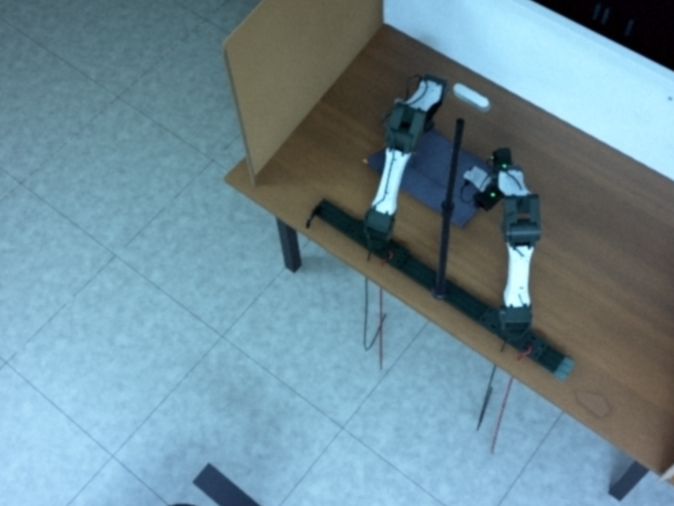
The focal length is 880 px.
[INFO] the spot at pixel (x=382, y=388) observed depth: 3.33 meters
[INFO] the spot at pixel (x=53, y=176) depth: 3.86 meters
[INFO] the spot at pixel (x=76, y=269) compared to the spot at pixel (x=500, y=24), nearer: the spot at pixel (x=500, y=24)
